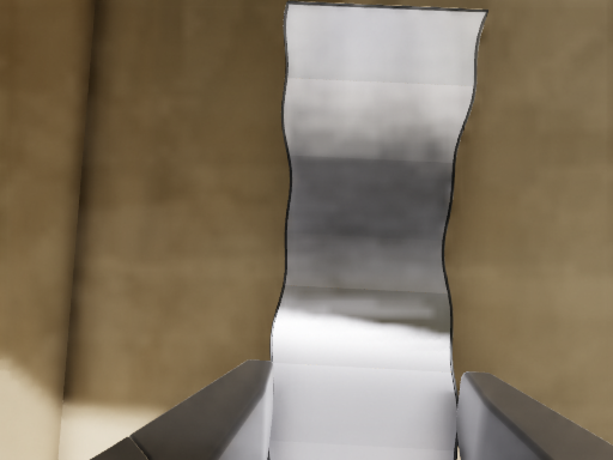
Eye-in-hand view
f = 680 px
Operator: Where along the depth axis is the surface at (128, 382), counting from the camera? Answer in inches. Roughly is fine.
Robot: 7 inches.
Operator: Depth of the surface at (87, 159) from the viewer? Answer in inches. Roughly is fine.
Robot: 7 inches.
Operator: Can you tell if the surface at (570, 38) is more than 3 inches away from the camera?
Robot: Yes.
